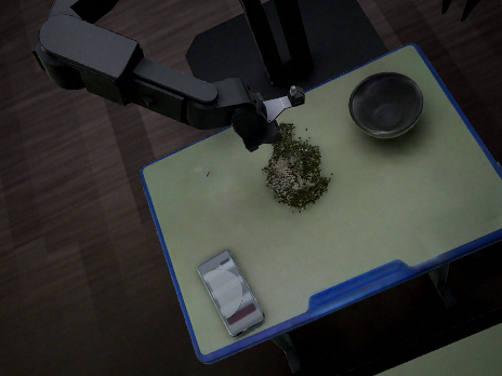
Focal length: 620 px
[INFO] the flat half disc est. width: 5.6 centimeters.
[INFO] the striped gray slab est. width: 7.6 centimeters.
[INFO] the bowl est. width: 14.2 centimeters.
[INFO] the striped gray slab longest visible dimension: 16.2 centimeters.
